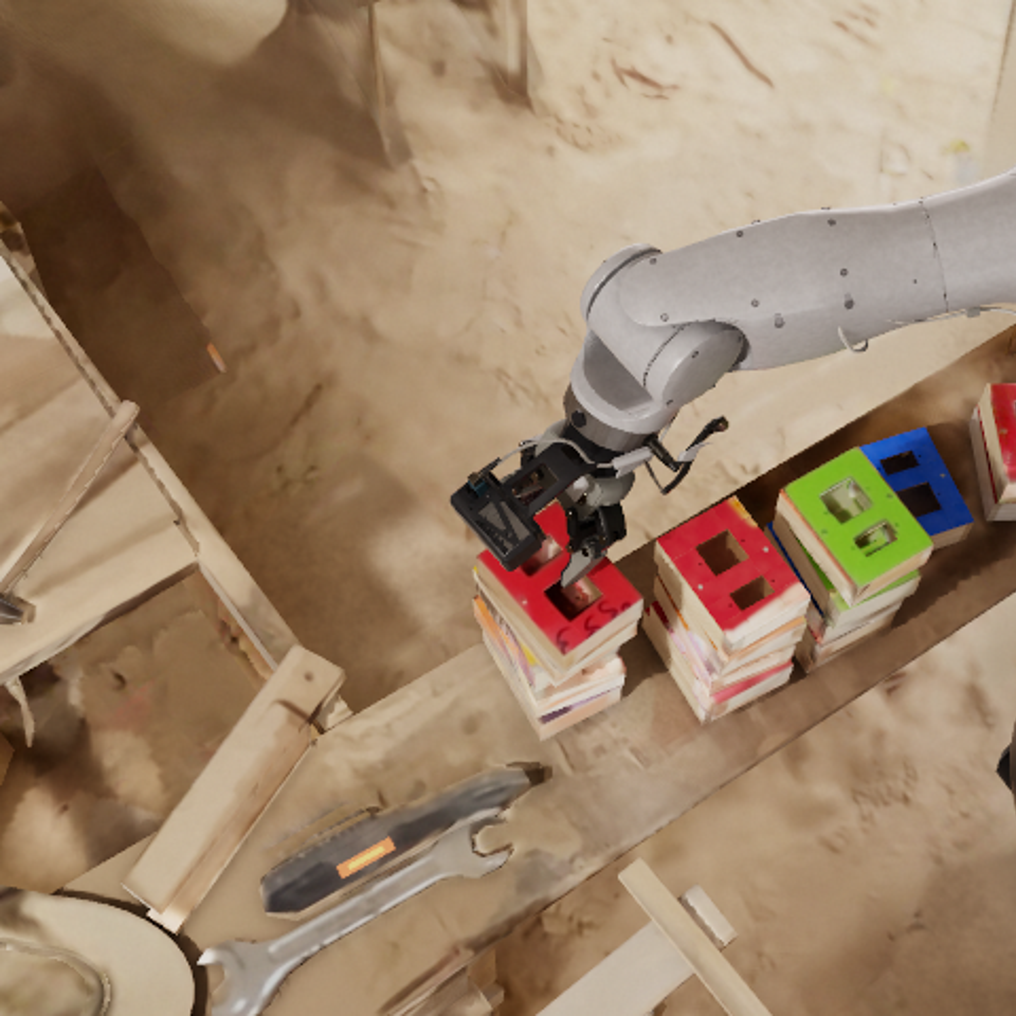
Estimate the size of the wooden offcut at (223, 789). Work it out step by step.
True span ≈ 25.5 cm
Endpoints: (140, 901), (322, 658)
Apparent span = √((322 − 140)² + (901 − 658)²) = 304 px
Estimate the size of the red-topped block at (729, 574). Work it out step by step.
True span ≈ 11.7 cm
Endpoints: (691, 521), (772, 634)
Apparent span = √((772 − 691)² + (634 − 521)²) = 139 px
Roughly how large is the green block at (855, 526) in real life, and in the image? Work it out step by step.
True span ≈ 11.7 cm
Endpoints: (813, 470), (895, 579)
Apparent span = √((895 − 813)² + (579 − 470)²) = 136 px
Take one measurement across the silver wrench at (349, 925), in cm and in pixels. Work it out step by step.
True span ≈ 26.7 cm
Endpoints: (214, 990), (511, 848)
Apparent span = √((511 − 214)² + (990 − 848)²) = 329 px
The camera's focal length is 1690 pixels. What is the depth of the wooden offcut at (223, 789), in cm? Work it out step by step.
Depth = focal length × true span / apparent span = 1690 × 25.5 / 304 = 141.8 cm
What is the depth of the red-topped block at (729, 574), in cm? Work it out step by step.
Depth = focal length × true span / apparent span = 1690 × 11.7 / 139 = 142.3 cm
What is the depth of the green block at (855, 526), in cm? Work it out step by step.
Depth = focal length × true span / apparent span = 1690 × 11.7 / 136 = 145.4 cm
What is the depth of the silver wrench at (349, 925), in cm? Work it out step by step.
Depth = focal length × true span / apparent span = 1690 × 26.7 / 329 = 137.2 cm
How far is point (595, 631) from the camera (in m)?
1.321
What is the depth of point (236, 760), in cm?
146.0
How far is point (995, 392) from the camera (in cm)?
163.4
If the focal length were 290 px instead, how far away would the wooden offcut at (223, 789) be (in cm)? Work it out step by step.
Depth = focal length × true span / apparent span = 290 × 25.5 / 304 = 24.3 cm
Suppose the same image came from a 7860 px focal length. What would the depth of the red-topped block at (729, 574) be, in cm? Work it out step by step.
Depth = focal length × true span / apparent span = 7860 × 11.7 / 139 = 661.6 cm
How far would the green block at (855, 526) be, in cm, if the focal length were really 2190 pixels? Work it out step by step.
Depth = focal length × true span / apparent span = 2190 × 11.7 / 136 = 188.4 cm
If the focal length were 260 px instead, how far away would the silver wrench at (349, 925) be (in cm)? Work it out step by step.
Depth = focal length × true span / apparent span = 260 × 26.7 / 329 = 21.1 cm
